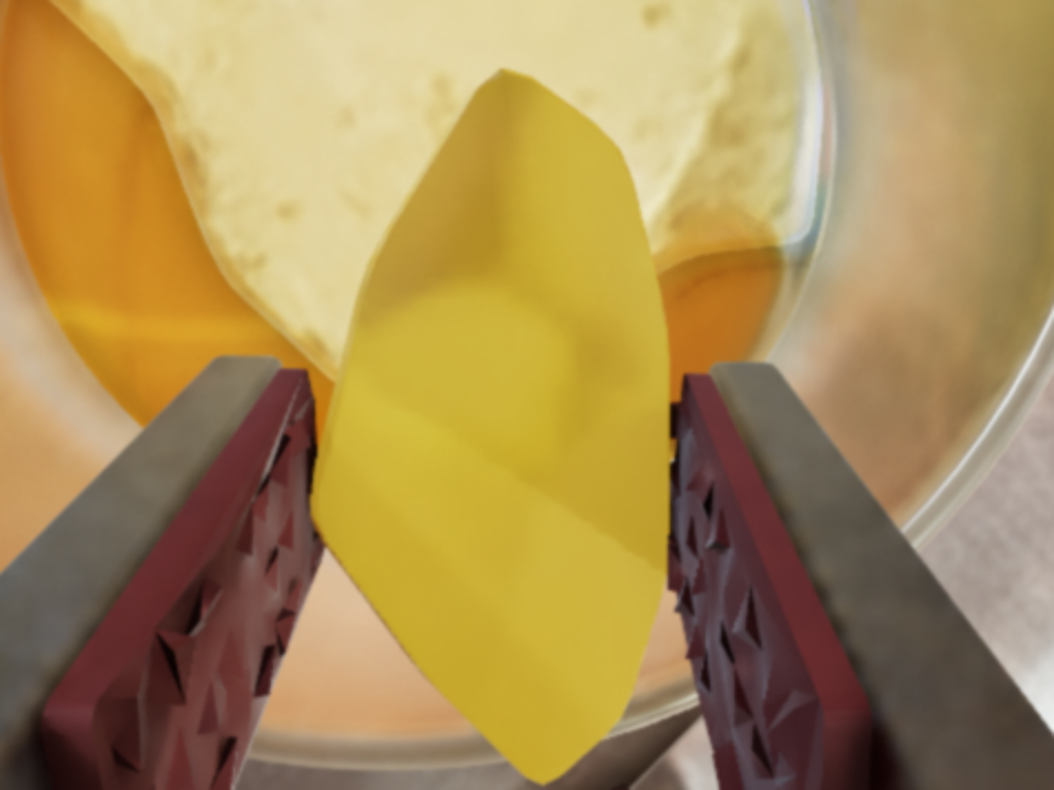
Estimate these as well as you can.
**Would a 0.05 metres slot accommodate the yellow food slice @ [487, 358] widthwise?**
Yes

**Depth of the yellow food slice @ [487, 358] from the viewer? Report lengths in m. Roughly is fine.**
Around 0.07 metres

